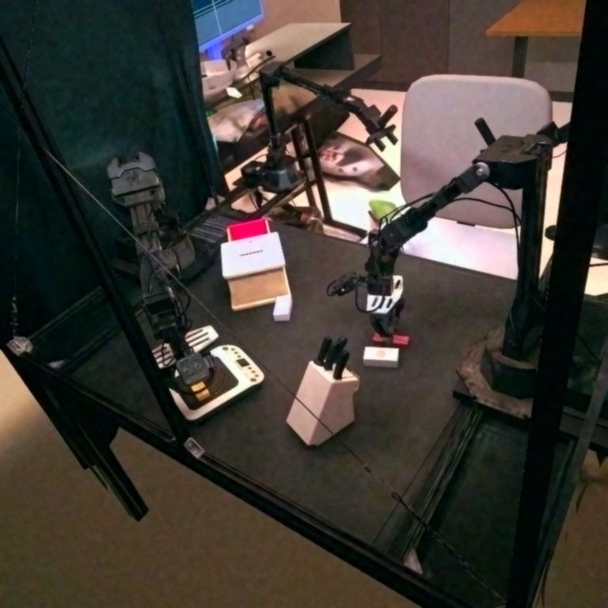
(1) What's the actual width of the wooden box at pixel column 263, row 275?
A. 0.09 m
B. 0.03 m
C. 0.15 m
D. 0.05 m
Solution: C
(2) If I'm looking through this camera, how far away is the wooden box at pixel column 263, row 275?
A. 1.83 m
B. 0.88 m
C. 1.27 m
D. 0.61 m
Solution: C
